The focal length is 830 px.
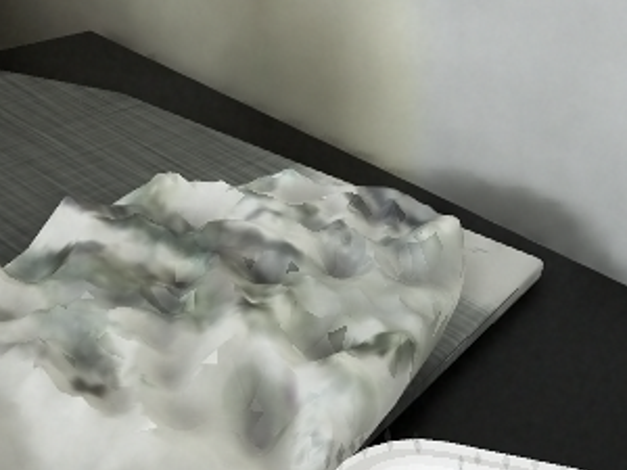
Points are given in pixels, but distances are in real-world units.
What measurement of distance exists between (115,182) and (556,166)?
0.17m

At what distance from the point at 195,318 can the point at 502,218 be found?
17.8cm

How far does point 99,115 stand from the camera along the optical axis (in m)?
0.37

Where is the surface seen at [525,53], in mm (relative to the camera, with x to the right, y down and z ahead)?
(83, -70, 324)

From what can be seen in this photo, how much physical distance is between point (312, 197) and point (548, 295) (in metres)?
0.10

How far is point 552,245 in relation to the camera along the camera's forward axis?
1.131 feet

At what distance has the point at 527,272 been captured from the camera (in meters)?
0.30

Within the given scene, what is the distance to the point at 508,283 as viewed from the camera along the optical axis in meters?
0.29

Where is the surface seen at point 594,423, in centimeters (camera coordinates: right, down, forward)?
(8.8, 5.9, 24.9)

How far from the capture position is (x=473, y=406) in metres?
0.25

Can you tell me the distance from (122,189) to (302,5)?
5.04 inches

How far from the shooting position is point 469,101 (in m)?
0.35

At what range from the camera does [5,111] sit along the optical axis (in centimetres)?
36.6

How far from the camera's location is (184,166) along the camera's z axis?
1.123 feet

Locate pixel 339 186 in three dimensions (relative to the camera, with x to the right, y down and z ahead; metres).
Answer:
(0.010, -0.016, 0.293)

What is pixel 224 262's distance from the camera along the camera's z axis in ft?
0.78
